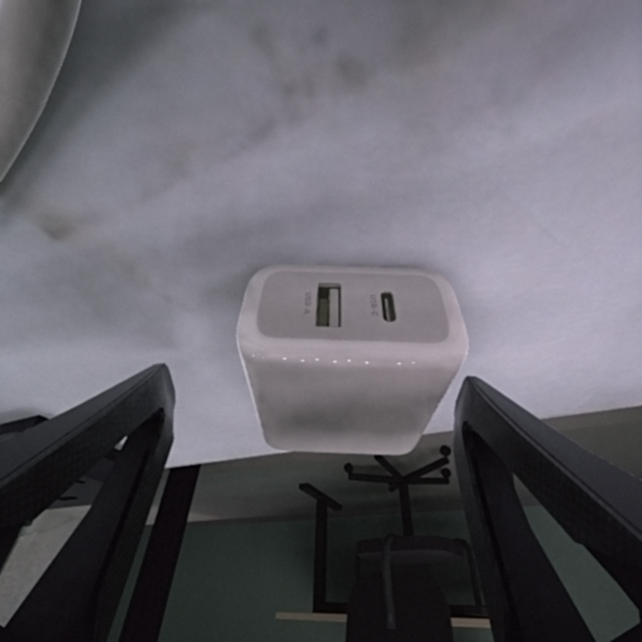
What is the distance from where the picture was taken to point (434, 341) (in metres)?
0.068

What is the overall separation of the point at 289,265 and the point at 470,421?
5.9cm

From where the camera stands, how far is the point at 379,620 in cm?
147.8

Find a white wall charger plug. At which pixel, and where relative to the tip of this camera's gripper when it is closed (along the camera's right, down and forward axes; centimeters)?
(345, 364), offset (0.7, -1.1, -3.2)

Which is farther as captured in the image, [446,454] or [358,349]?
[446,454]

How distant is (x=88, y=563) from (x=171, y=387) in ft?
0.138

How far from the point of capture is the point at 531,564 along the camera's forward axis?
0.248ft

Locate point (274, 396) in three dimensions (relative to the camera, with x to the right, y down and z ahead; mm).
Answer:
(-10, 17, 77)

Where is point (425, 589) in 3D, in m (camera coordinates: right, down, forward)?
(0.434, 1.110, 1.461)

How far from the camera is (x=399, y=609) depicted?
1.464 m

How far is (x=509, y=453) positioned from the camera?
0.072 metres

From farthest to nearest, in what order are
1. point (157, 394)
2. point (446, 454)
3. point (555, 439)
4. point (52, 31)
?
point (446, 454), point (157, 394), point (555, 439), point (52, 31)

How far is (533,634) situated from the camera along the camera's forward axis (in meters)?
0.069

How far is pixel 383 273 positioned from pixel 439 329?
1.9 cm

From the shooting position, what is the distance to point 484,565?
0.260 feet

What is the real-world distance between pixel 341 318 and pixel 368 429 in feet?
0.110

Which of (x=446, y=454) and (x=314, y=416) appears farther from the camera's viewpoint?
(x=446, y=454)

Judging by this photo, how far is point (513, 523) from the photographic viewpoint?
8.0cm
